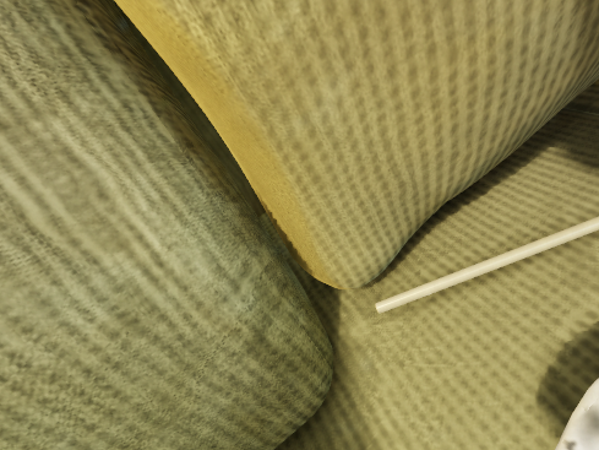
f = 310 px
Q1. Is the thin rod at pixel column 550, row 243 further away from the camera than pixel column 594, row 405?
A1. Yes.

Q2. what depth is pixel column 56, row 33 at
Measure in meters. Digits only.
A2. 0.113

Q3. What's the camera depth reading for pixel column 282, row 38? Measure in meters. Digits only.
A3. 0.093

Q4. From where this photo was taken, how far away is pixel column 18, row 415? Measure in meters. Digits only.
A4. 0.101

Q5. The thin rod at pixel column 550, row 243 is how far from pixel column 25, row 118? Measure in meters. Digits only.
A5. 0.221

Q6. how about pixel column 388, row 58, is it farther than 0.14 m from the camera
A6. No.

